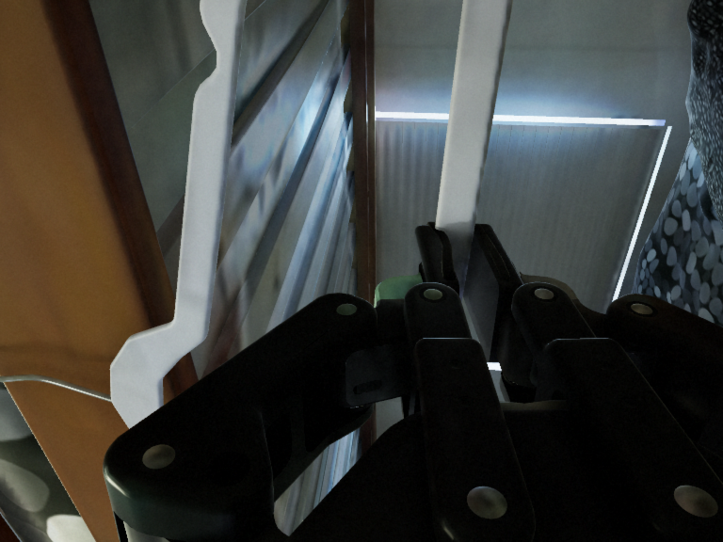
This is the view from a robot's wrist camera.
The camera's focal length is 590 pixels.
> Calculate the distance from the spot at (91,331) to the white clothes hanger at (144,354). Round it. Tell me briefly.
0.05 m or so.
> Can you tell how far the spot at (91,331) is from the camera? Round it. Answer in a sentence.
I'd estimate 0.27 m.
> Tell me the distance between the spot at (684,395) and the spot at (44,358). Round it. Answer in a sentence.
I'd say 0.28 m.
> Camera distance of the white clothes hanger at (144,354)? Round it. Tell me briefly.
About 0.24 m.
